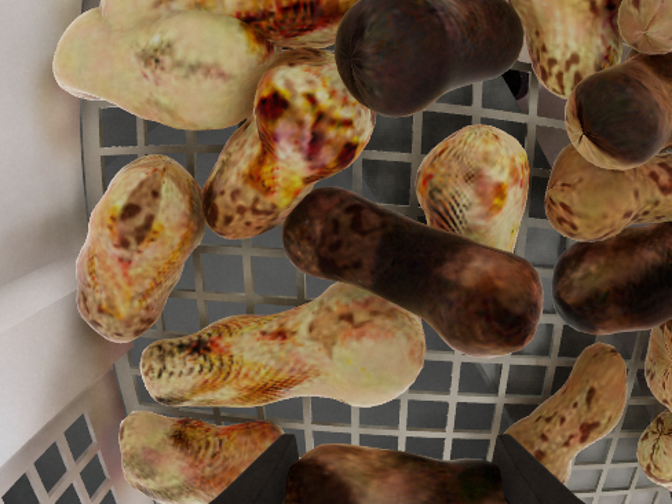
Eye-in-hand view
(1) The point at 587,99 vs the point at 515,168, which is nearer the lens? Answer in a sentence.
Solution: It looks like the point at 587,99 is nearer.
(2) Is the gap between the camera and the point at 603,131 smaller than 50 mm?
Solution: Nope.
(3) what's the real distance the point at 515,168 to the point at 587,99
Report lengths in mm. Tell me briefly.
Solution: Roughly 26 mm in a straight line.
(4) Range to the point at 438,417, in mm? Answer in a sentence.
Solution: It's roughly 594 mm from the lens.
